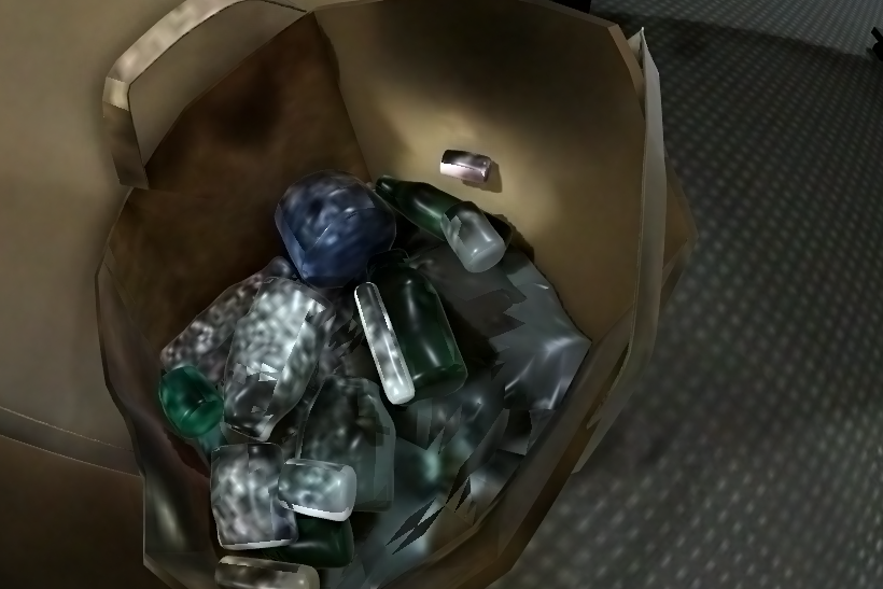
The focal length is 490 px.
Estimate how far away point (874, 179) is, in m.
0.664
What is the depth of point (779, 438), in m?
0.480
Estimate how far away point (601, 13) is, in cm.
84.9
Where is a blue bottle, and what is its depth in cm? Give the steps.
Location: (352, 226)
Edge pixels: (290, 256), (373, 191)
Span in the image = √((373 − 290)² + (256 − 191)²) = 105 px
True span ≈ 5.8 cm
Distance = focal length × true span ÷ span in the image = 490 × 5.8 ÷ 105 = 27.1 cm
